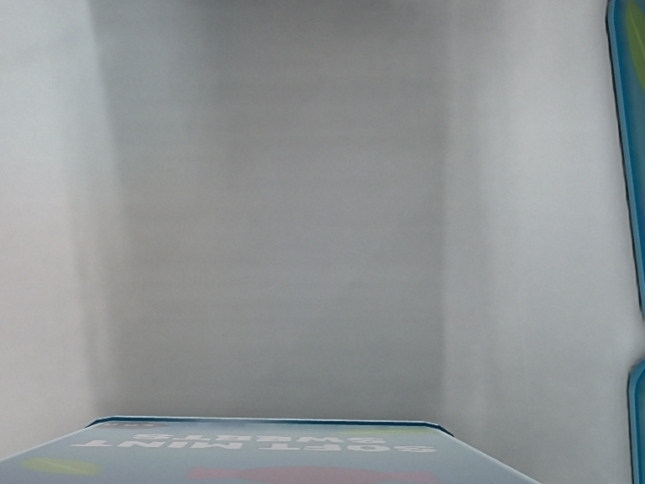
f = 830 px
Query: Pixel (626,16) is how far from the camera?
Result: about 175 mm
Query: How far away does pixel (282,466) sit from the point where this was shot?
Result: about 112 mm
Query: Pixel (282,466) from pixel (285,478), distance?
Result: about 10 mm
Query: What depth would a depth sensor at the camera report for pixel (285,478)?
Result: about 101 mm
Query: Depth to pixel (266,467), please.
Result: about 111 mm
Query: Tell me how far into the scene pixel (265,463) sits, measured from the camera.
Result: about 115 mm
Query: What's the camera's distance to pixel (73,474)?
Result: about 101 mm
